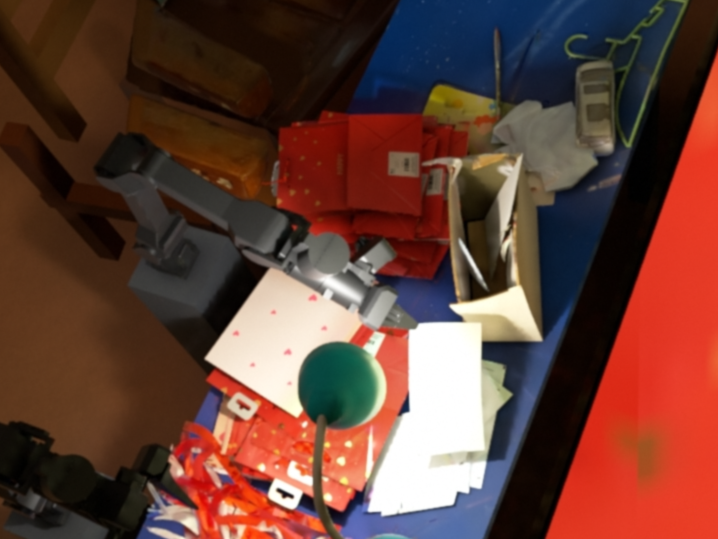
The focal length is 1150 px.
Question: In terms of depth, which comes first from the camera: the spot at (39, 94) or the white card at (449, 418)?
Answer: white card at (449, 418)

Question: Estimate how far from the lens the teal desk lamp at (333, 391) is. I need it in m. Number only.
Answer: 1.31

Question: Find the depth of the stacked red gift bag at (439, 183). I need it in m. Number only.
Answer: 1.92

